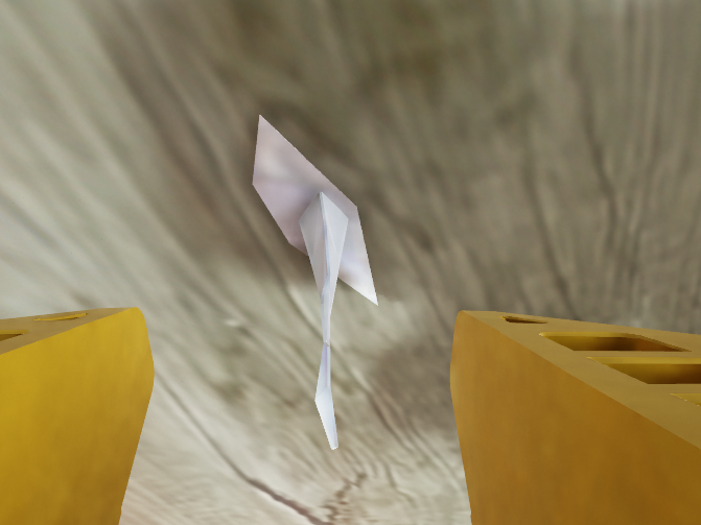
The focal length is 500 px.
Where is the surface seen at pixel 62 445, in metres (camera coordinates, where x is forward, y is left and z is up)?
(0.053, 0.031, -0.020)

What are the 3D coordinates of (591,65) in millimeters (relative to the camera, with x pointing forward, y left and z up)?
(107, -51, 42)

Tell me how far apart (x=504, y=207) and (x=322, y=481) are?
158 mm

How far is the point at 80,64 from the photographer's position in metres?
0.104

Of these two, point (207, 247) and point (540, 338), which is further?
point (207, 247)

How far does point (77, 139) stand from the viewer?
0.115 meters

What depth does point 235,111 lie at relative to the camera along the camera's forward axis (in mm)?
112

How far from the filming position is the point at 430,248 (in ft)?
0.454

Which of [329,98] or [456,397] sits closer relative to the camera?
[456,397]

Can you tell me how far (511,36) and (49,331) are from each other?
9.8 cm

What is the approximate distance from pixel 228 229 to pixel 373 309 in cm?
5.1

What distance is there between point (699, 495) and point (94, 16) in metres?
0.117

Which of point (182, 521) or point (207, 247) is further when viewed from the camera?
point (182, 521)

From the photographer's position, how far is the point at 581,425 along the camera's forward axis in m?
0.037

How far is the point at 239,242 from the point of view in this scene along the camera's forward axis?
0.445 feet

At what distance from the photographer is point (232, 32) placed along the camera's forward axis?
0.101m

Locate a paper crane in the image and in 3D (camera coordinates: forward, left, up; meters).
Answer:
[299, 184], at (0.122, 0.013, 0.019)

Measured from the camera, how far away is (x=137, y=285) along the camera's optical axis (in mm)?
145
